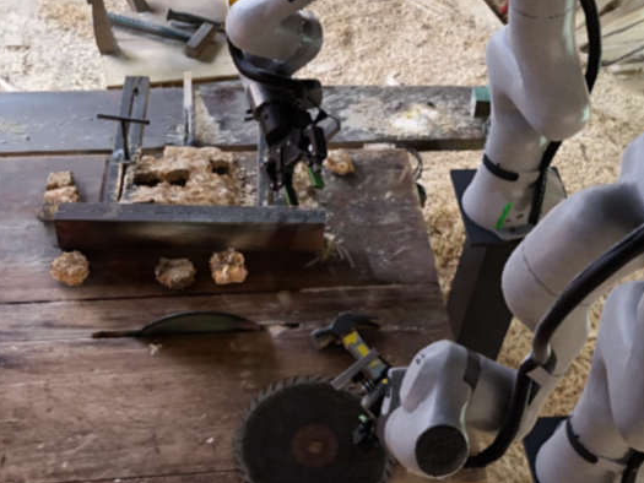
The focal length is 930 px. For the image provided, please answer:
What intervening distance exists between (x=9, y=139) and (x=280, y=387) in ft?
3.10

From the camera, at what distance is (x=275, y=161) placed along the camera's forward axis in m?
1.64

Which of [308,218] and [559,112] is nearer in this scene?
[559,112]

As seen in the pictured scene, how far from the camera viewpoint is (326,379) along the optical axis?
64.87 inches

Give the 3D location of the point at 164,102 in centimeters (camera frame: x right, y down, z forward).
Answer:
(-37.7, -33.4, 224.7)

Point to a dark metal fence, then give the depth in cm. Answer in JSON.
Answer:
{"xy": [108, 226], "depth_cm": 175.1}

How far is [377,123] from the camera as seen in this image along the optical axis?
2257 millimetres

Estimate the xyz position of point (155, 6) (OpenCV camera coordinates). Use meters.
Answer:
(-0.501, -0.705, 2.810)

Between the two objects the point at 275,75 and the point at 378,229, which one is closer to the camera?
the point at 275,75

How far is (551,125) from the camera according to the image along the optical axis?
1.59 meters

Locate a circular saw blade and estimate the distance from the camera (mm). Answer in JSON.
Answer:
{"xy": [287, 481], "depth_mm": 1518}

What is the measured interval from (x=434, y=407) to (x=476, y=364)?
86 millimetres

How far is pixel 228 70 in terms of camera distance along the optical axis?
2.63 m

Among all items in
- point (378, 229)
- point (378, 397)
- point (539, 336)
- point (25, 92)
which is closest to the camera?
point (539, 336)

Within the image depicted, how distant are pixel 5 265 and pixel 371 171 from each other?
763 mm

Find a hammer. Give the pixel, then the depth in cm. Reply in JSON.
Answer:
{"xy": [198, 42], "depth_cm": 264.3}

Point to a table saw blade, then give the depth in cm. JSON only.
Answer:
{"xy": [203, 318], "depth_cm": 166.9}

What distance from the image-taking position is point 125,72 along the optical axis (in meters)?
2.58

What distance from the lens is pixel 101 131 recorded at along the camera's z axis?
2.17 meters

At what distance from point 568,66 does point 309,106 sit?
454 millimetres

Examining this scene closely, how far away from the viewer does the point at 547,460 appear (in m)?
1.52
